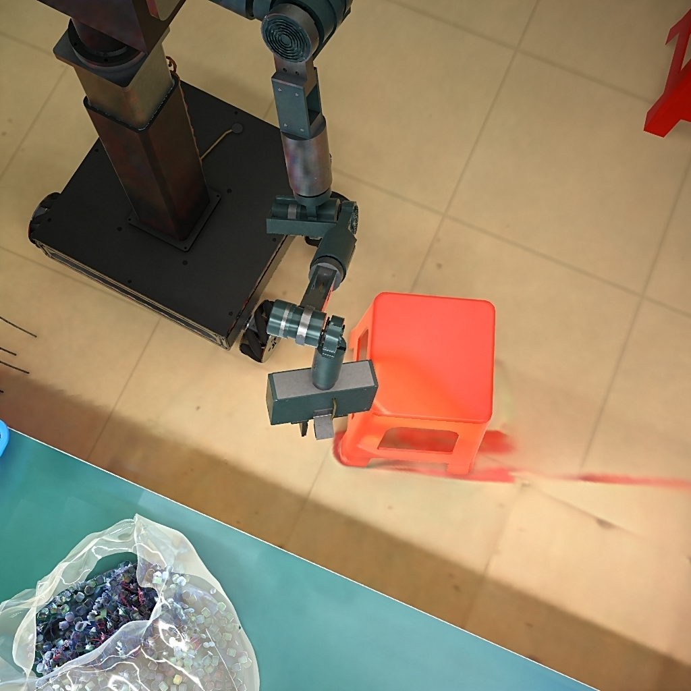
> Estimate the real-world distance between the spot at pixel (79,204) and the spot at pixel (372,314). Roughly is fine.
Roughly 0.8 m.
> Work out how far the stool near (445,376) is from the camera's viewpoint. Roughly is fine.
Roughly 1.9 m from the viewpoint.
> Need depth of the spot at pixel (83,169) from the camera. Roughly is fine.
Its depth is about 2.2 m.
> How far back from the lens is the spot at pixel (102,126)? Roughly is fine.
That's 1.7 m.
